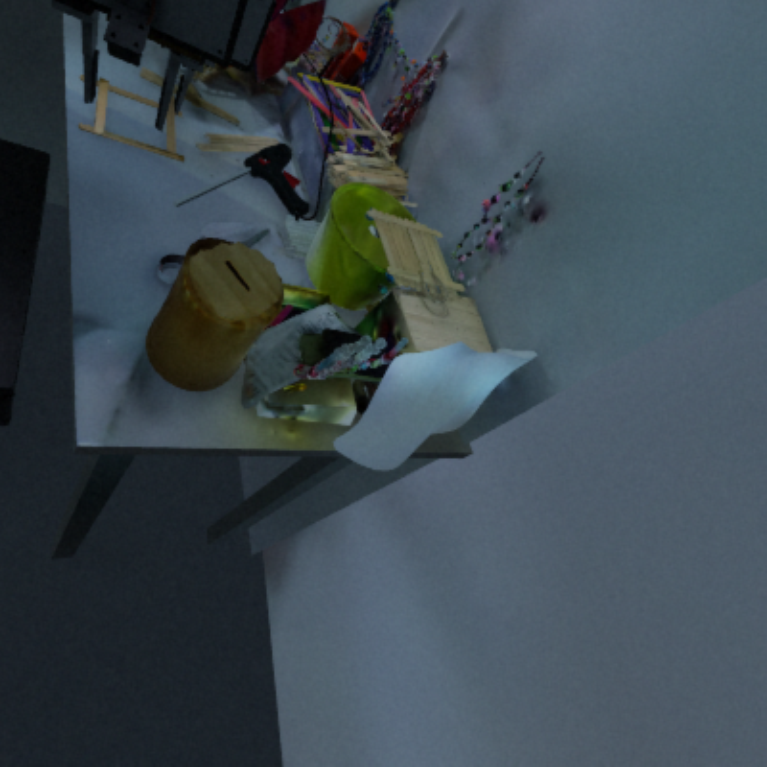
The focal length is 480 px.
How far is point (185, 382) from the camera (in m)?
0.442
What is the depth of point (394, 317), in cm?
54.2
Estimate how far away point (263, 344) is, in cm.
48.5
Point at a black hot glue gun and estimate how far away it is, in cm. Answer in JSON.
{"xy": [273, 158], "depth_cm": 67.6}
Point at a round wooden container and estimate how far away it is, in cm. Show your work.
Pixel: (209, 346)
Endpoints: (180, 388), (249, 248)
Apparent span = √((249 − 180)² + (388 − 248)²) = 156 px
Actual span ≈ 14.3 cm
Depth = focal length × actual span ÷ apparent span = 480 × 14.3 ÷ 156 = 44.0 cm
